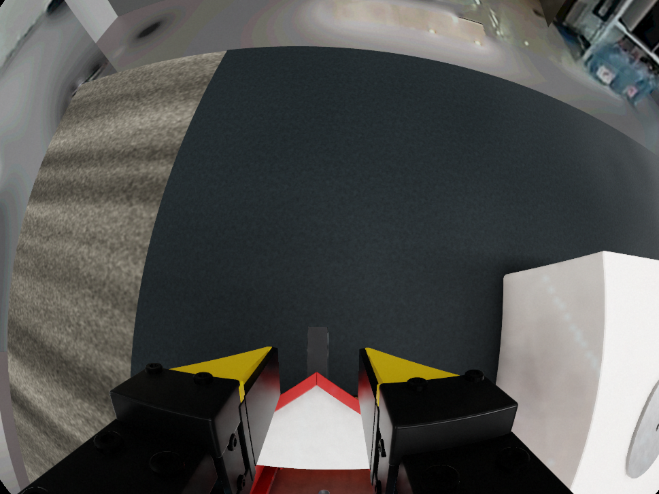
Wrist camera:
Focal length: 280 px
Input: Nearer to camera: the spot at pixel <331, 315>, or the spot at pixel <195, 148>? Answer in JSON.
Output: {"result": "spot at pixel <331, 315>"}
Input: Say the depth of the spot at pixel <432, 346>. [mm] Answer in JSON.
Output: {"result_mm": 263}
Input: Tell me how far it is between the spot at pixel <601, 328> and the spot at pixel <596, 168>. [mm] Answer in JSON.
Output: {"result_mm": 371}
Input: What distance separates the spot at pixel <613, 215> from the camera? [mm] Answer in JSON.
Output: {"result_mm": 291}
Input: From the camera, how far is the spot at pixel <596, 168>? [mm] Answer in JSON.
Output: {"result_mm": 310}
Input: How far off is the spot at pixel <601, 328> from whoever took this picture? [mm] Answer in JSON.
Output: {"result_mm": 126}
